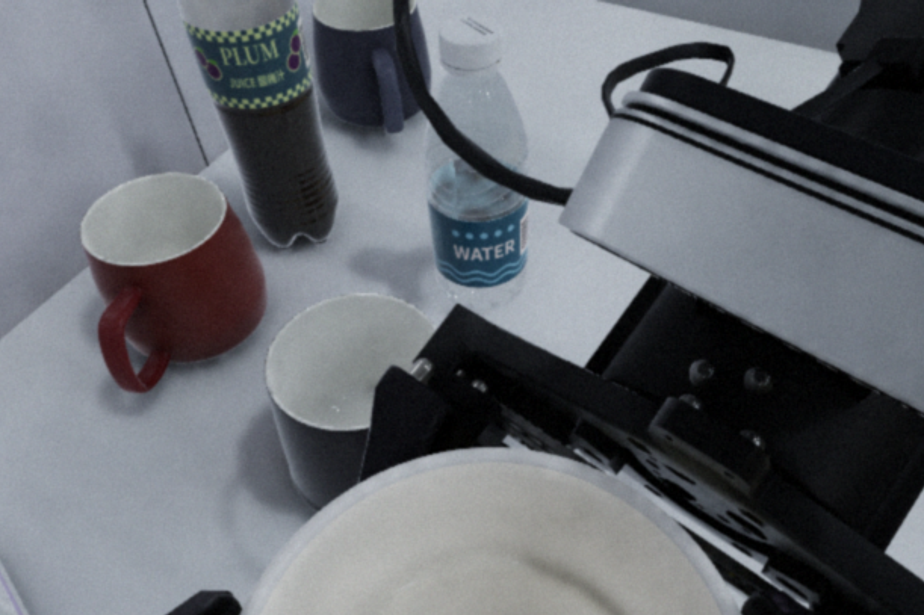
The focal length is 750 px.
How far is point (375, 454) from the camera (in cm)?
16.3
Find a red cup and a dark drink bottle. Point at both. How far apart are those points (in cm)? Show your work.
Red cup: pixel (162, 275), depth ≈ 39.7 cm
Dark drink bottle: pixel (271, 123), depth ≈ 43.5 cm
Gap in the image plane ≈ 10.4 cm
Depth gap = 43.5 − 39.7 = 3.8 cm
Distance = √(gap in the image plane² + depth gap²) = √(10.4² + 3.8²) = 11.1 cm
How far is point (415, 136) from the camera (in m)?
0.603
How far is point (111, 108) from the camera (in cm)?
49.6
